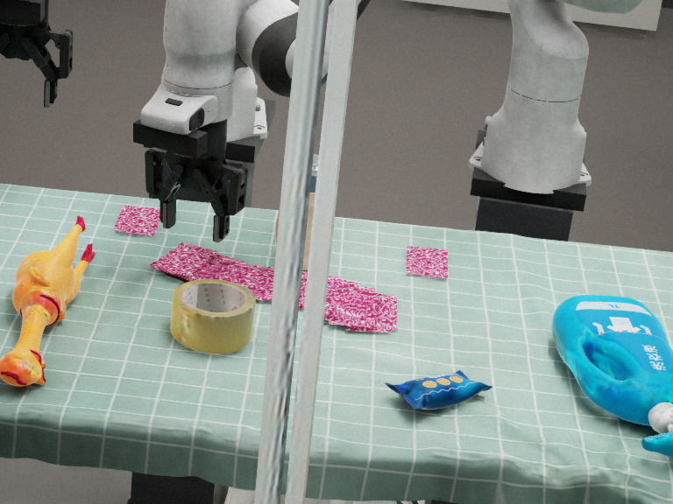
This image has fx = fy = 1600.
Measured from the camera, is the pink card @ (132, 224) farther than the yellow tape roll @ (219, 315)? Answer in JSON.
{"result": true}
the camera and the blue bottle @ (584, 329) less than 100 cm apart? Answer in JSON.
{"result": false}
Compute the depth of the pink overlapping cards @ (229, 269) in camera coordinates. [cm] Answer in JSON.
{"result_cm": 208}
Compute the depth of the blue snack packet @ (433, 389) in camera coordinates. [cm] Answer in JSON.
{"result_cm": 181}
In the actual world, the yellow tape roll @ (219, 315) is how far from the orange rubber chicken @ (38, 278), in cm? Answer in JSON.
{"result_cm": 22}
